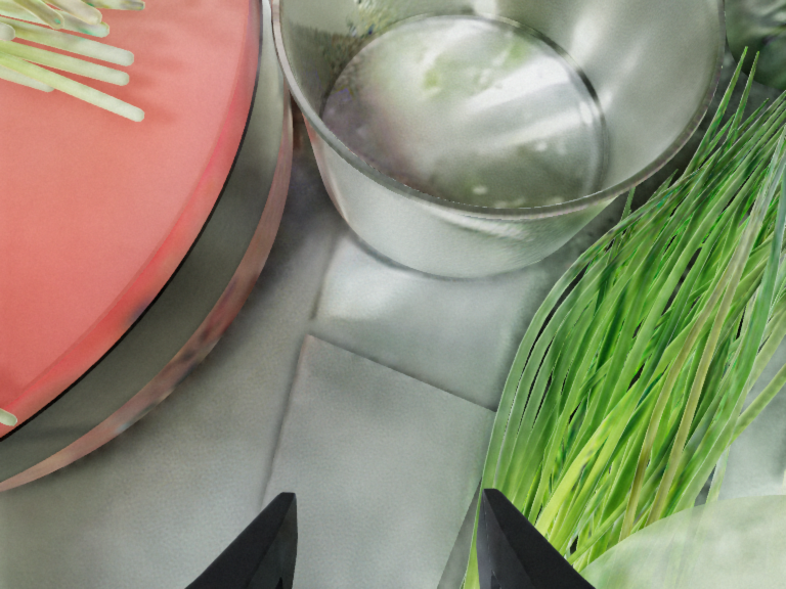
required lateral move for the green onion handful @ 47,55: left
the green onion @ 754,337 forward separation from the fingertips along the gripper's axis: 15.4 cm
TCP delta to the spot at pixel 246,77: 6.1 cm to the left, 7.6 cm up and 16.6 cm forward
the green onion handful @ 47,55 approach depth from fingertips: 14.5 cm
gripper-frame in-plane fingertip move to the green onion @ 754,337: 17.1 cm to the right and 3.9 cm down
